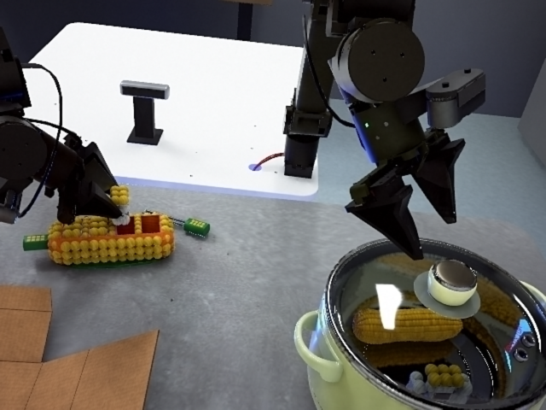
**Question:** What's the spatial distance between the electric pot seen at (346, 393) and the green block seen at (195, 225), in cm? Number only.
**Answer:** 39.7

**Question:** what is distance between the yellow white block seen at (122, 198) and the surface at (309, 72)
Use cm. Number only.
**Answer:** 33.7

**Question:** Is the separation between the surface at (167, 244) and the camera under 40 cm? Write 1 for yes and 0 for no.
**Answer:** 0

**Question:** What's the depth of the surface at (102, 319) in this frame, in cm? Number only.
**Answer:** 71.7

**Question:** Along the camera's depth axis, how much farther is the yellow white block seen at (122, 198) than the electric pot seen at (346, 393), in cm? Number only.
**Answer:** 19.5

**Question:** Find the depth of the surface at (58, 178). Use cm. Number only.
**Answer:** 68.4

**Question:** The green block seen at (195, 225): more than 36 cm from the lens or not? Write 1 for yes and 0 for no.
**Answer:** 1

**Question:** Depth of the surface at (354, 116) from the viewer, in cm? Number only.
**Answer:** 52.2

